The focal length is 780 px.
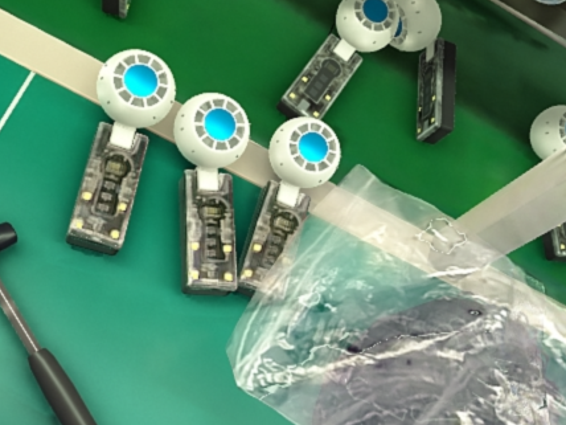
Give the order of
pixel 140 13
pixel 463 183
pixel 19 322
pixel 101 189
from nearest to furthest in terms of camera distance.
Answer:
pixel 19 322 < pixel 101 189 < pixel 140 13 < pixel 463 183

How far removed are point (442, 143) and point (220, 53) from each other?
25.6 cm

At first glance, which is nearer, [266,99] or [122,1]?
[122,1]

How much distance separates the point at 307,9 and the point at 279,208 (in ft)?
0.849

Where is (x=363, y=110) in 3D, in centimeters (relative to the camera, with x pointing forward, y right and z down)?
(81.7, 8.3, -10.6)

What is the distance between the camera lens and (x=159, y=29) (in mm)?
758

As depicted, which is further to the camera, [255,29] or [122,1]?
[255,29]

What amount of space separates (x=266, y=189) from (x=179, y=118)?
9.9 centimetres

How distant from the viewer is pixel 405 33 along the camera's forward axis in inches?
32.89

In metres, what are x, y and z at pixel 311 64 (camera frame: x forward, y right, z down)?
(0.782, 0.028, -0.147)

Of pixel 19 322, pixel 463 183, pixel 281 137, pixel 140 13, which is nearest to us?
pixel 19 322

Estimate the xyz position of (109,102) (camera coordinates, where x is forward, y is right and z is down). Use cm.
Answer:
(64.6, -14.1, -8.9)

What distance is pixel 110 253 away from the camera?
2.089 feet

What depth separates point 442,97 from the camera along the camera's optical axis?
805 millimetres

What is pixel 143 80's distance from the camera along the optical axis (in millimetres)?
647

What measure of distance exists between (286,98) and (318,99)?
0.034 meters

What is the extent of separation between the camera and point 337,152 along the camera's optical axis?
0.695 metres

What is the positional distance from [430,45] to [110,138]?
373 millimetres

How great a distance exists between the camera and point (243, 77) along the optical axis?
77.5cm

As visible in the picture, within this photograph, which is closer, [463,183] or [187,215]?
[187,215]

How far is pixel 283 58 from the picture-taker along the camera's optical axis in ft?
2.633

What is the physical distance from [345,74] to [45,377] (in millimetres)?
416

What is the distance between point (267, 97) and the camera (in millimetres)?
777
